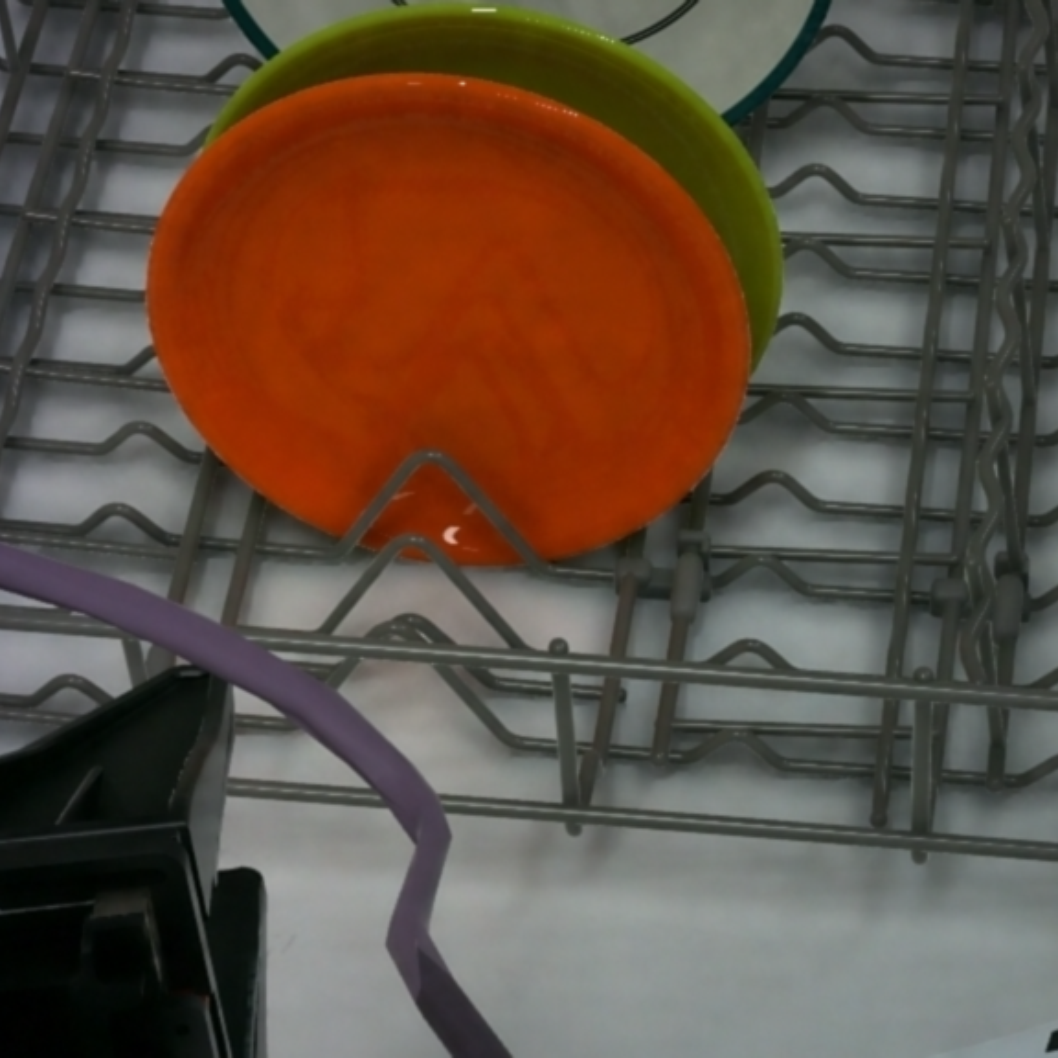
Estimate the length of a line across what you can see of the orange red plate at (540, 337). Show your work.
Physical span ≈ 15.2 cm
Edge pixels: (147, 277), (751, 347)
Span in the image = √((751 - 147)² + (347 - 277)²) = 608 px
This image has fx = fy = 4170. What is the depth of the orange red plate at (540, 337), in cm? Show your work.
Distance = focal length × physical span / span in the image = 4170 × 15.2 / 608 = 104.2 cm
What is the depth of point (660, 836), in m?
1.035
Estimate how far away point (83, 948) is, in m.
0.683
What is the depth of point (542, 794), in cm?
104.5
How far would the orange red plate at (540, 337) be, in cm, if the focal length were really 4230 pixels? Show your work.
Distance = focal length × physical span / span in the image = 4230 × 15.2 / 608 = 105.8 cm
